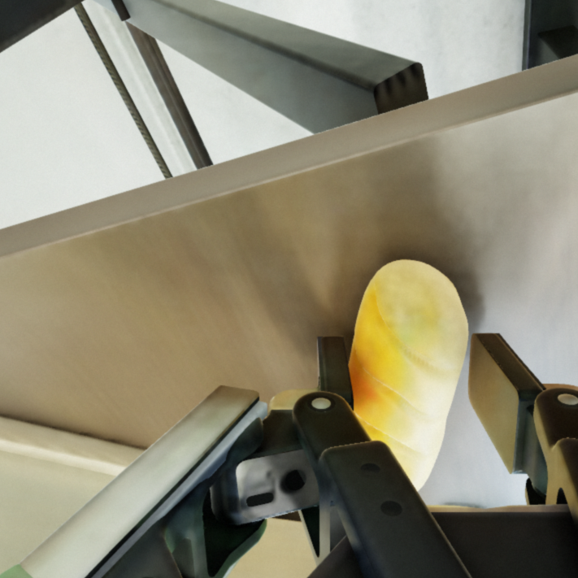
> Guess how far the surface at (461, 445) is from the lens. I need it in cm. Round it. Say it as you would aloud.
Twenty-one centimetres
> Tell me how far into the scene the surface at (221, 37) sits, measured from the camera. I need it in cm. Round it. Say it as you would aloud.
Twenty-three centimetres
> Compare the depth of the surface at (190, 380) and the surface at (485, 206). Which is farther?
The surface at (190, 380)
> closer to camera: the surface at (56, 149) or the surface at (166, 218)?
The surface at (166, 218)
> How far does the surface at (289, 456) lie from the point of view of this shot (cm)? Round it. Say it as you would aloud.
Twelve centimetres
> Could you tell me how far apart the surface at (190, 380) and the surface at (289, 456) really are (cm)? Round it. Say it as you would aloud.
Eight centimetres
